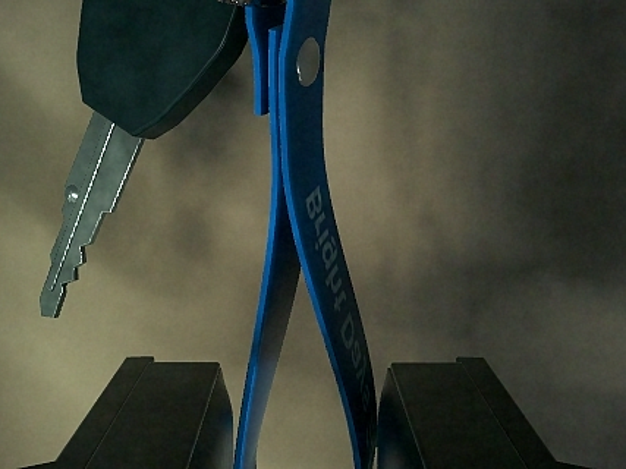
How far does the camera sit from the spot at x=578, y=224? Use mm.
Around 178 mm.
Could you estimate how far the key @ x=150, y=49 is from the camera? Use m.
Around 0.122 m.
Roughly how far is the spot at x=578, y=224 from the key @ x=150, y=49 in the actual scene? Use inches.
Around 3.9 in.
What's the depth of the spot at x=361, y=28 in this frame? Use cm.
Around 16.3 cm.
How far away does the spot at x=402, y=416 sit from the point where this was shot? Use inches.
Around 4.6 in.
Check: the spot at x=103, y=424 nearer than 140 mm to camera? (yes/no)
Yes.
